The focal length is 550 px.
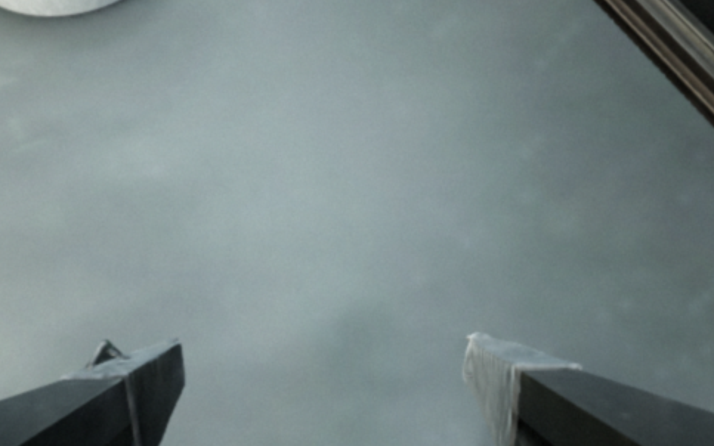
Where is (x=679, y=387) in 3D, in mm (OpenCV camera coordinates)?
(132, 68, 239)

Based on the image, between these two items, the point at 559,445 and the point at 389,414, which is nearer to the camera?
the point at 559,445

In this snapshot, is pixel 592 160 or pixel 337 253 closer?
pixel 337 253

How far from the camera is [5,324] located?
0.733ft

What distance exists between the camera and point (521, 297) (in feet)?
0.811

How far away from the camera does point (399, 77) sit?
285mm

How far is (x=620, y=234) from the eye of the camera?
262mm

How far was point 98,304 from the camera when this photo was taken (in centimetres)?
23.0

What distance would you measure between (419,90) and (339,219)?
83 millimetres

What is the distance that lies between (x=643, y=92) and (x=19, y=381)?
323mm

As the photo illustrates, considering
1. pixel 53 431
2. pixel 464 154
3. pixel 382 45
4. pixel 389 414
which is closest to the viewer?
pixel 53 431

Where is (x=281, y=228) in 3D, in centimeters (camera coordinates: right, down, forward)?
(-3.5, 0.2, 25.0)

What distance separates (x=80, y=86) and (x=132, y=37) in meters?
0.038

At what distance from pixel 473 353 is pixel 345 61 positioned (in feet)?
0.650

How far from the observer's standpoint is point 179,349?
0.129 metres

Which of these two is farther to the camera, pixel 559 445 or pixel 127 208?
pixel 127 208

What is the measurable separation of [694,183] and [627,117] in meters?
0.044

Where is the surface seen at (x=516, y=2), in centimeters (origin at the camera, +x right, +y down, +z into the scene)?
(8.9, -12.4, 31.0)

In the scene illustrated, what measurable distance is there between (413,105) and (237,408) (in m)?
0.165

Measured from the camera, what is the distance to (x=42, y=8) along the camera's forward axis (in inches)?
10.82

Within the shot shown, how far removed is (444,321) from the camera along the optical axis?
24.0 centimetres

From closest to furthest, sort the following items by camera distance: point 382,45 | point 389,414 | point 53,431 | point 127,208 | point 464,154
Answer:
point 53,431 → point 389,414 → point 127,208 → point 464,154 → point 382,45

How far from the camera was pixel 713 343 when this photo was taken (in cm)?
24.7
